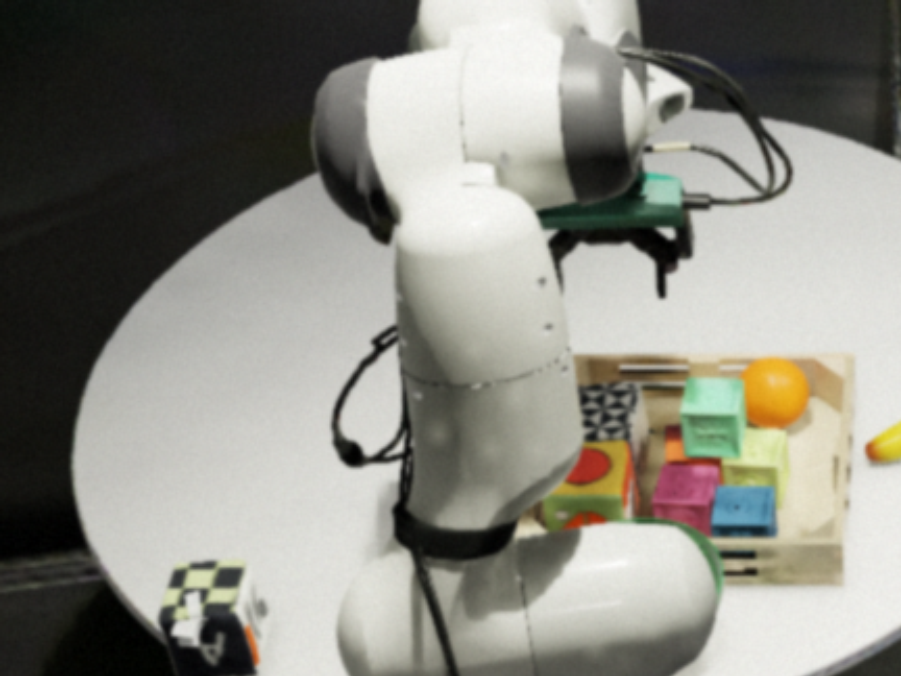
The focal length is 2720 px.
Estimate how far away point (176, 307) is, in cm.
289.4
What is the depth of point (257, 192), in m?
3.32
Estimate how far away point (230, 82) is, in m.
3.22
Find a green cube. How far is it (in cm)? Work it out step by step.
Pixel: (708, 407)
Endpoints: (713, 378), (713, 456)
Span in the image = 456 - 378 = 78 px
Actual span ~ 7.4 cm
Distance from the camera = focal length * actual span / span in the image = 2720 * 7.4 / 78 = 258.1 cm
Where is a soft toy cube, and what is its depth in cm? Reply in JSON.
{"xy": [220, 618], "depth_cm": 239.7}
